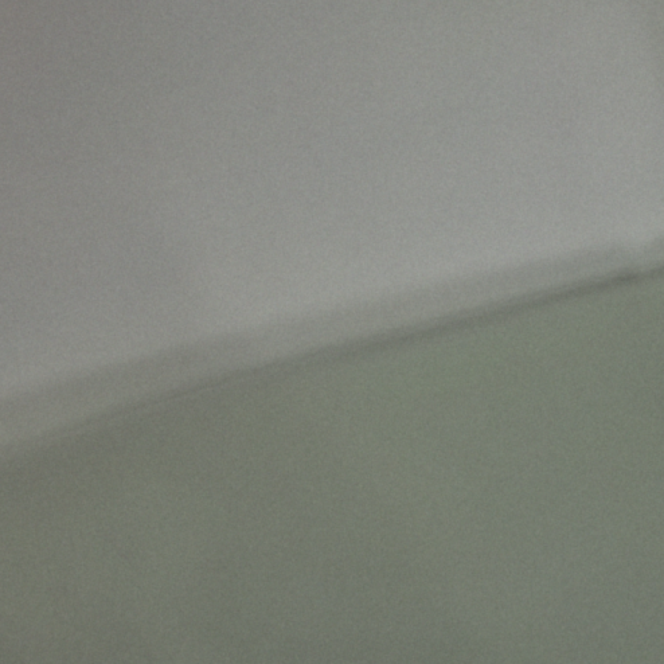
**closer one? the surface at column 627, row 555 / the surface at column 445, row 332
[1] the surface at column 627, row 555 [2] the surface at column 445, row 332**
1

**The surface at column 590, row 584 and the surface at column 393, row 346: which one is nearer to the camera?
[1] the surface at column 590, row 584 [2] the surface at column 393, row 346**
1

**Depth of the surface at column 114, row 635 from the viewer?
[1] 13 centimeters [2] 48 centimeters [3] 25 centimeters**
1

**Range to the surface at column 530, row 442?
[1] 57 centimeters [2] 29 centimeters [3] 115 centimeters [4] 14 centimeters**
4

**Find the distance between the surface at column 445, row 332 and the surface at column 469, row 621.
[1] 7 centimeters [2] 3 centimeters [3] 13 centimeters [4] 25 centimeters**
1

